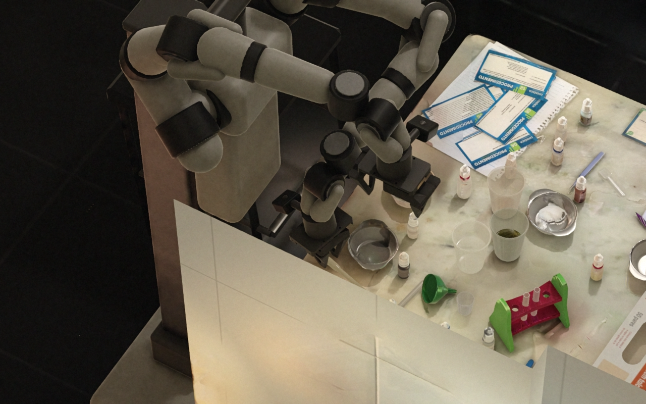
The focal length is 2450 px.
**Depth of the steel bowl @ column 556, row 228 from the viewer? Reply in plain English.**
About 4.48m.

**how far is it the steel bowl @ column 556, row 228 to the green funnel @ column 436, row 286
Reply in plain English.**
Straight line: 0.26m.

**For the green funnel @ column 436, row 286 and point column 64, row 387, whose distance to the camera is larger? Reply in plain English.**
It would be point column 64, row 387.

